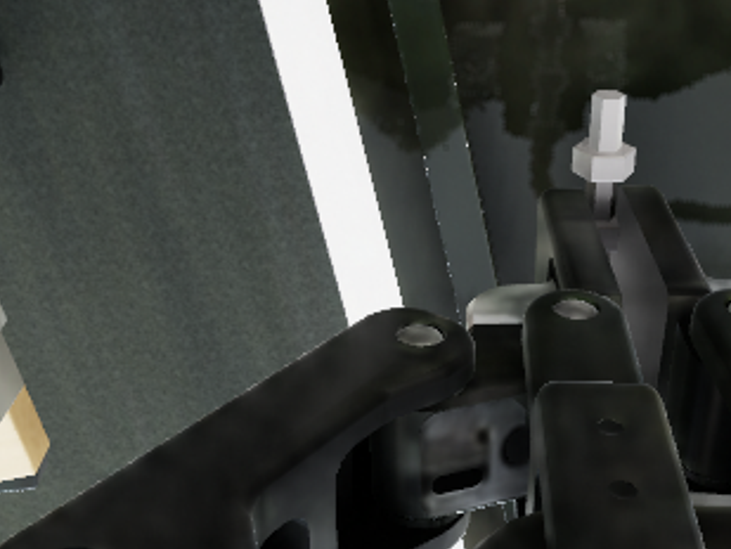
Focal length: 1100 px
**Question:** Can you tell how far pixel (576, 356) is from the camera?
**Answer:** Approx. 4.6 inches

**Question:** Need to know the nearer one: pixel (727, 3) or pixel (154, 417).
**Answer:** Pixel (727, 3)

**Question:** So which is further, pixel (5, 218) or pixel (386, 455)?
**Answer:** Pixel (5, 218)

**Question:** How far away does pixel (497, 292) sit from the point where this was shot?
**Answer:** Approx. 5.6 inches

**Question:** Tell me the distance between the camera and pixel (363, 254).
**Answer:** Approx. 20.5 inches

**Question:** Estimate, in the real 3D scene, the distance from pixel (497, 292) to pixel (363, 254).
**Answer:** Approx. 14.9 inches

**Question:** Length of the straight line joining pixel (386, 455) and pixel (154, 417)?
**Answer:** Approx. 51.4 inches

**Question:** Estimate the distance that separates pixel (727, 3) and pixel (5, 218).
**Answer:** Approx. 46.7 inches

